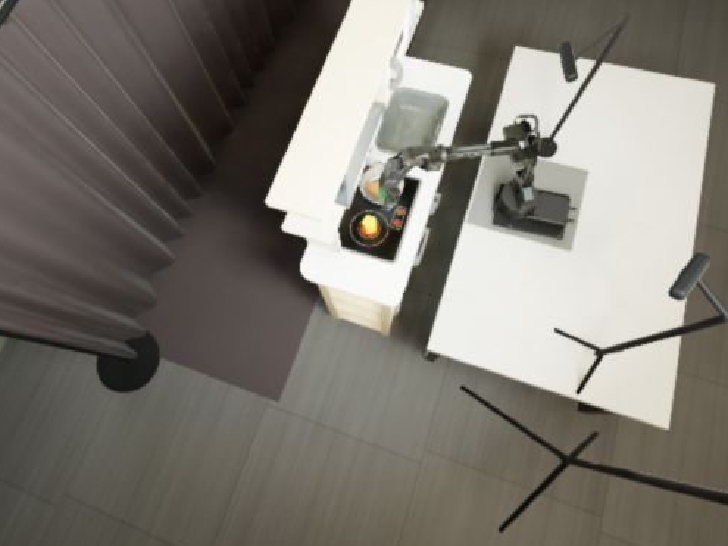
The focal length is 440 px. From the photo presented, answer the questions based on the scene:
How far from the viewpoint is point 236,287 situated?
179.2cm

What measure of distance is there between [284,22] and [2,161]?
1605 millimetres

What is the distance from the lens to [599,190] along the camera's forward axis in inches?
55.40

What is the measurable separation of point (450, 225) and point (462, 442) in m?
0.834

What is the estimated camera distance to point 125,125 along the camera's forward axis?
1.413 metres

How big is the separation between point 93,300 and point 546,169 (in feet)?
5.176

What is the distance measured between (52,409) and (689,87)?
256.0 centimetres

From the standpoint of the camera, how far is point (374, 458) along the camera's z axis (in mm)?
1591

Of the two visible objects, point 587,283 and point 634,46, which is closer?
point 587,283

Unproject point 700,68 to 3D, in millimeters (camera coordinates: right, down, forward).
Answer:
(1473, -899, 2042)

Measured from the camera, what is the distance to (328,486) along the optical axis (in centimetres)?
156.6

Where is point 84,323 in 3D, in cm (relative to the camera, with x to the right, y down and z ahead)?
(-94.4, 16.9, 142.8)

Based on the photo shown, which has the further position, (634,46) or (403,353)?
(634,46)

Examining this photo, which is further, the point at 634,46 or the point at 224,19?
the point at 634,46

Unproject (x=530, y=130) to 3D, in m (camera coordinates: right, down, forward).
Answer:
(0.375, -0.325, 1.030)

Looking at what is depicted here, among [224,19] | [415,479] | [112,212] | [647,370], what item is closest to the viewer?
[647,370]

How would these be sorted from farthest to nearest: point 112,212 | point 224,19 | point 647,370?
point 224,19 → point 112,212 → point 647,370

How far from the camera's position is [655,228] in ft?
4.476

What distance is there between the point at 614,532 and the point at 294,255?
4.824ft

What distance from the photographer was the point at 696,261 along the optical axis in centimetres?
77.5

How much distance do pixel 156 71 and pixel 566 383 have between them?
1.615 meters

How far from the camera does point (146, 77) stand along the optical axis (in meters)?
1.394

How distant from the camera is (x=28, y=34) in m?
0.988
